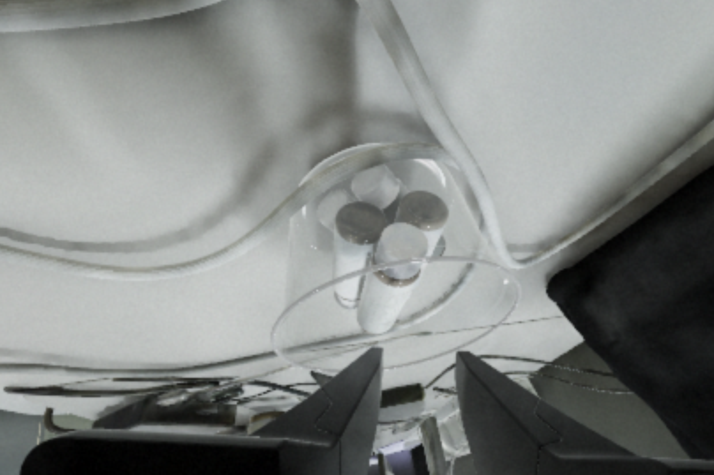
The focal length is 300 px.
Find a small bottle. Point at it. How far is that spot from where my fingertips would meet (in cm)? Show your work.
Where the fingertips would meet: at (419, 365), depth ≈ 10.5 cm
Small bottle: at (382, 313), depth ≈ 15.6 cm
Ahead = object depth − fingertip depth = 15.6 − 10.5 = 5.1 cm
Right of the fingertips ≈ -1.4 cm
Down from the fingertips ≈ -0.7 cm
Distance = √(ahead² + right² + down²) = √(5.1² + (-1.4)² + (-0.7)²) = 5.3 cm
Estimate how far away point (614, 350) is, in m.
0.250
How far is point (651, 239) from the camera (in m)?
0.242
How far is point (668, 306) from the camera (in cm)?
22.6
